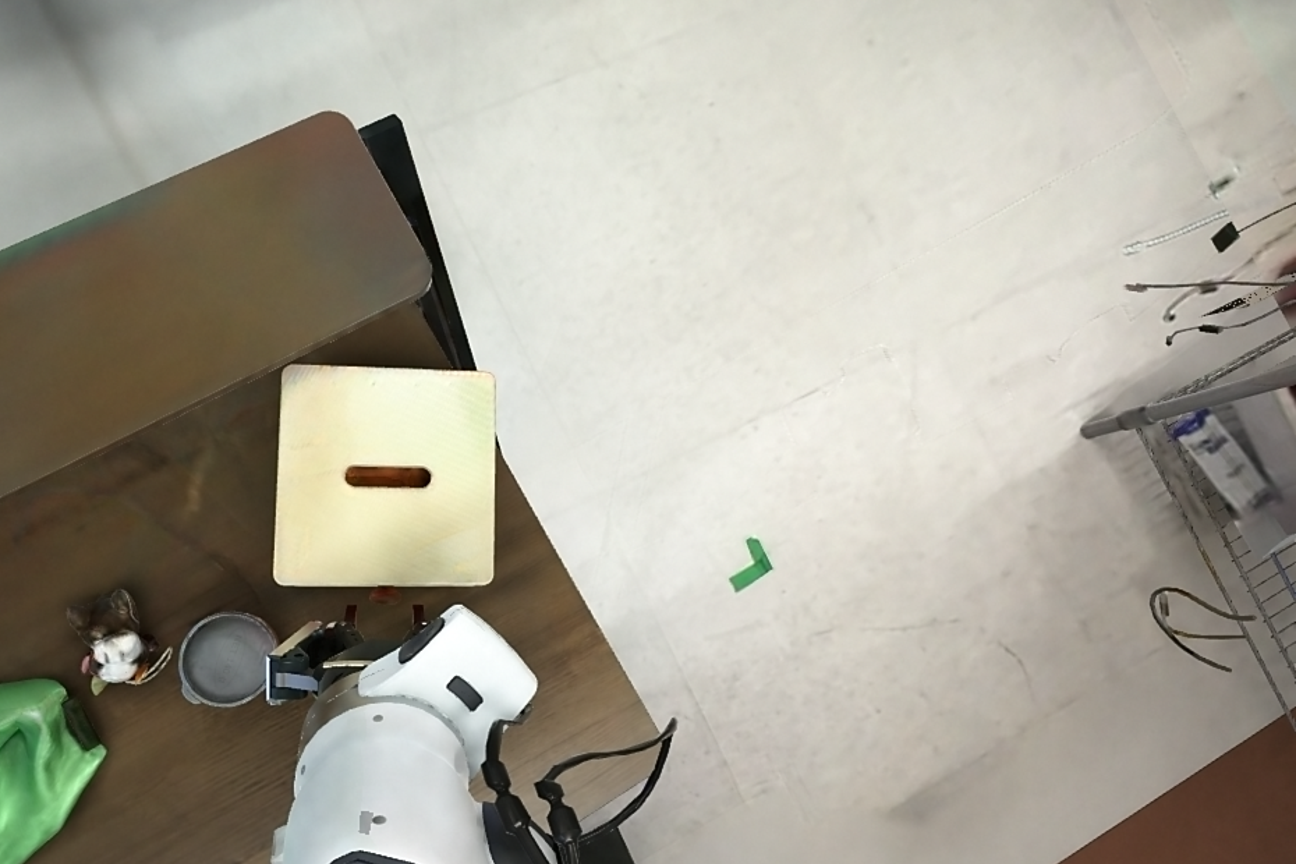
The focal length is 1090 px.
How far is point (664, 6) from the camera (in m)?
1.766
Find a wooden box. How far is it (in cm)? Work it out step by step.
Pixel: (461, 428)
Endpoints: (381, 604), (390, 368)
Size in pixels = sqrt((390 - 381)^2 + (604 - 368)^2) = 236 px
Real size ≈ 16.9 cm
Distance from the camera = focal length * real size / size in pixels = 1090 * 16.9 / 236 = 78.1 cm
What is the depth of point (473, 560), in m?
0.753
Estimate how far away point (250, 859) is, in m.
0.800
